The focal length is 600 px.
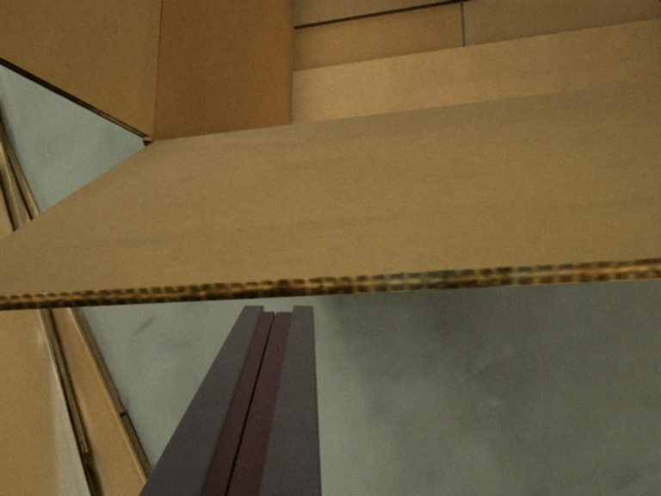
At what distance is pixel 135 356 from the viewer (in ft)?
1.665

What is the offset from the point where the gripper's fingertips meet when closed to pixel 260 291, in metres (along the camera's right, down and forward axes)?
(-0.007, -0.010, 0.033)

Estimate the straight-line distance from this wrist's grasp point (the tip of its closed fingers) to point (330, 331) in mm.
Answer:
362

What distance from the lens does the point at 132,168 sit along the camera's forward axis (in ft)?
0.832

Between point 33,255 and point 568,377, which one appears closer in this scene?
point 33,255

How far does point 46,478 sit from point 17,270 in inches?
14.47

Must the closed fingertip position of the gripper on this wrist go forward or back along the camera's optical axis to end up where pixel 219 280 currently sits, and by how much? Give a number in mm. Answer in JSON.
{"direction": "forward", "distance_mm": 35}

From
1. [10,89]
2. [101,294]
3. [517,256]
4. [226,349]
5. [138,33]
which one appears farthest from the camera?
[10,89]

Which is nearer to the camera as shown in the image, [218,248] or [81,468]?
[218,248]

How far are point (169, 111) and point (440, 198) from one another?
0.192 m

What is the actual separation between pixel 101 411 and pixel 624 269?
1.502 feet

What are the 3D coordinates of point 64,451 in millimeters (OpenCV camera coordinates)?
(-208, 159, 470)

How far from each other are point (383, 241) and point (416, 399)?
31.7cm

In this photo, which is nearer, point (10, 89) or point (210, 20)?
point (210, 20)

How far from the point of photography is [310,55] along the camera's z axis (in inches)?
20.43

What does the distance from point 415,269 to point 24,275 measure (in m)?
0.110

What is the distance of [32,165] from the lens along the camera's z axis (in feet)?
1.907

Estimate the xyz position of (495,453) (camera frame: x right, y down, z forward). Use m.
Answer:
(0.114, 0.142, 0.417)

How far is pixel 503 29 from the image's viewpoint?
1.566ft

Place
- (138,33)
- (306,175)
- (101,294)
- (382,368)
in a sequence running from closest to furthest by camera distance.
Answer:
1. (101,294)
2. (306,175)
3. (138,33)
4. (382,368)

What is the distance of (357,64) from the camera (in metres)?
0.500

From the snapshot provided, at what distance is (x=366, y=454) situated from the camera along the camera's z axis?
1.444ft

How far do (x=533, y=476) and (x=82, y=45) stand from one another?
0.374 metres

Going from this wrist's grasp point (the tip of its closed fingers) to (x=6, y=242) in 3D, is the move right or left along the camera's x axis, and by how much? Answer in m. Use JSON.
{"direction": "left", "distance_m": 0.096}

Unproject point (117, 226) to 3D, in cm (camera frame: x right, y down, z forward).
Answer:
(-6.7, -0.7, 19.0)

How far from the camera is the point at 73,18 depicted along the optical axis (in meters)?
0.253

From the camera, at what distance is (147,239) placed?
17.6 cm
